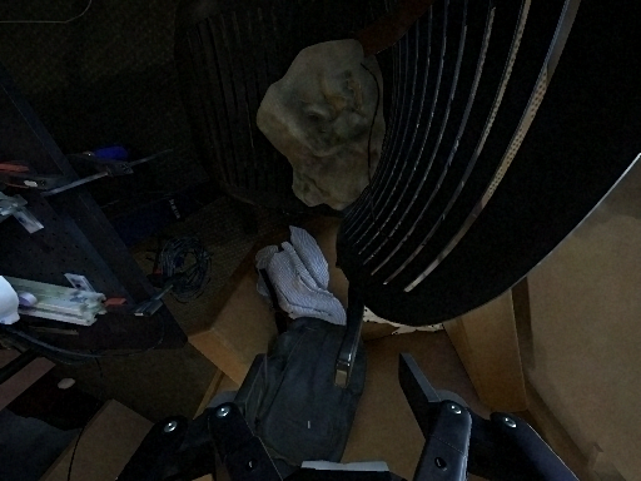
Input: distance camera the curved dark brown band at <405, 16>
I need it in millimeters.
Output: About 219 millimeters.
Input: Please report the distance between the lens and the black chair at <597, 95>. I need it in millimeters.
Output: That's 114 millimeters.
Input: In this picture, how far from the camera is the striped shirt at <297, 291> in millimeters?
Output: 675 millimeters, roughly.
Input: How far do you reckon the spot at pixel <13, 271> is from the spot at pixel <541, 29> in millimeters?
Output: 809 millimeters
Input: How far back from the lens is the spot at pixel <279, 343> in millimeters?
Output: Maybe 651 millimeters.
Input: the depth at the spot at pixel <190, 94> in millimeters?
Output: The camera is 470 millimeters from the spot at pixel <190, 94>.
